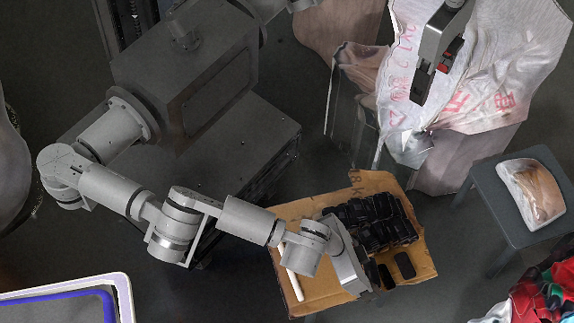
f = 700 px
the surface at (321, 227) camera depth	1.4 m
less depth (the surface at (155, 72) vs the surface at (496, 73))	the surface at (155, 72)
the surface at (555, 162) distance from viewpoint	2.2 m
